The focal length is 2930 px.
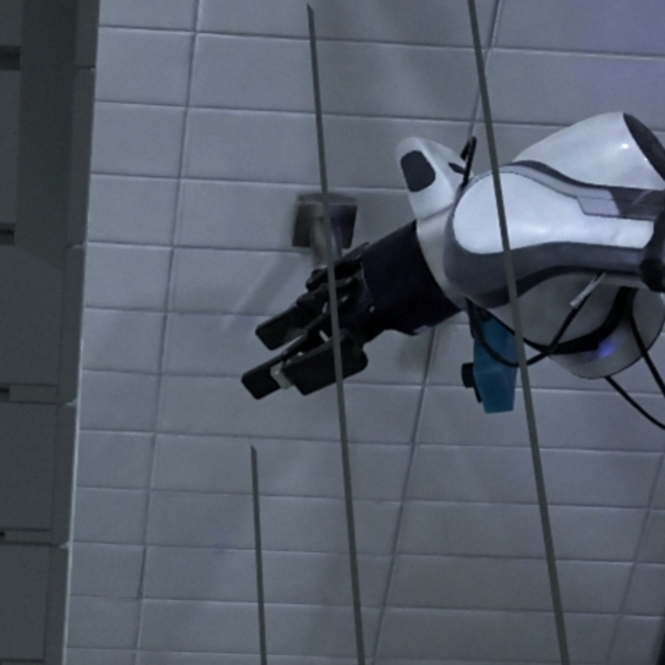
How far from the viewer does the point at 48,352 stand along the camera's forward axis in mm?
1007

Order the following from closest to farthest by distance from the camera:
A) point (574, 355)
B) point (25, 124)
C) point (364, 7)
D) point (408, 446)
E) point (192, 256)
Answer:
point (25, 124), point (574, 355), point (364, 7), point (192, 256), point (408, 446)

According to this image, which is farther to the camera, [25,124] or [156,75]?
[156,75]

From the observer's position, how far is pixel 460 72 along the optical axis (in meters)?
2.306

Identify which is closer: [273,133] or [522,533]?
[273,133]

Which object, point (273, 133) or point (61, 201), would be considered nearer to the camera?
point (61, 201)

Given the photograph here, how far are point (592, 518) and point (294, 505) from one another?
10.79 inches

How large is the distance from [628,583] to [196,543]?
41.0 centimetres

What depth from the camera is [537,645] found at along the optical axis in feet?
9.188

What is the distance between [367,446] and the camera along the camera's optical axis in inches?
102.18

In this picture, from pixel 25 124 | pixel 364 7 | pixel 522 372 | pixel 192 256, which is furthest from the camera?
pixel 192 256

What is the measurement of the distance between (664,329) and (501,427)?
0.177 meters

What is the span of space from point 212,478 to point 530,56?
0.536 metres

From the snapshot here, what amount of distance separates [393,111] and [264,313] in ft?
0.790

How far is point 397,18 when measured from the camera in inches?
89.15

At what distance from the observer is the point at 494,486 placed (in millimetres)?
2641

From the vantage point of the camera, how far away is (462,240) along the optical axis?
1.919 m

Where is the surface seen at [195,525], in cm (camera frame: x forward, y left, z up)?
(265.6, 12.5, -17.6)

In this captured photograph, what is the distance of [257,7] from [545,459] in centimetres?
57.5

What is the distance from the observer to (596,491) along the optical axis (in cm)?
265.3

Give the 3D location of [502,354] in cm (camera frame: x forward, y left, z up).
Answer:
(208.9, -12.1, -1.5)

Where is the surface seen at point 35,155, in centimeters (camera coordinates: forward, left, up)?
(94.6, 9.6, 5.7)

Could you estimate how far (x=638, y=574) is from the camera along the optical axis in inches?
107.75
